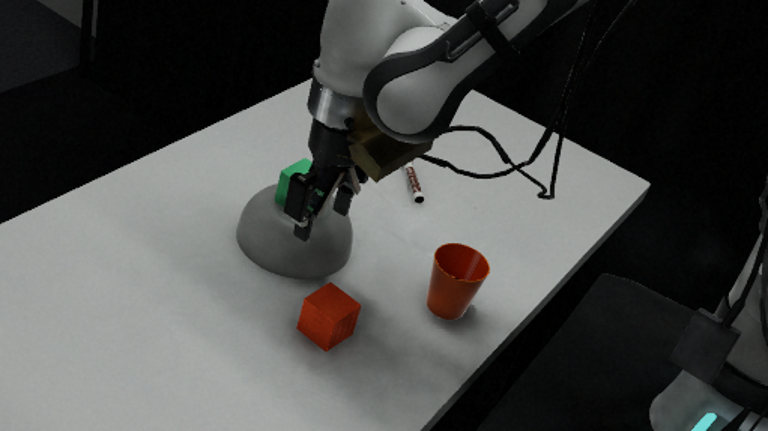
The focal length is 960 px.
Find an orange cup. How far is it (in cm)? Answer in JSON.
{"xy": [457, 283], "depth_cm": 127.8}
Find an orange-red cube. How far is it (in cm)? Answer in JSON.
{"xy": [331, 323], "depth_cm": 120.7}
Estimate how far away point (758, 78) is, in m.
1.77
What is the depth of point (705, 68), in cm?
182.2
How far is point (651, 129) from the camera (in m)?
1.93
